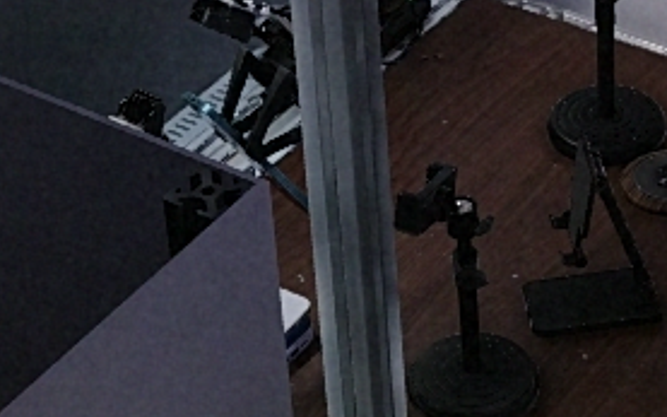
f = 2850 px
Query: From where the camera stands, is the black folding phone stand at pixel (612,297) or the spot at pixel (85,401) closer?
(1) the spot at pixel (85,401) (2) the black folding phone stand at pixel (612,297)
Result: 1
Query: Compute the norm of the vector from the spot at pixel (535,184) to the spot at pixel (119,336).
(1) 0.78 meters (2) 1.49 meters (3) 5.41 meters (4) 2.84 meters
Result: 2
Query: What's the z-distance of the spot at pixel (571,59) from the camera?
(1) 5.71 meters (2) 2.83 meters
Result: 2
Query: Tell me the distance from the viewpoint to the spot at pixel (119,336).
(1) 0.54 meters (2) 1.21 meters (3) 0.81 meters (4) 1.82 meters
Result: 2
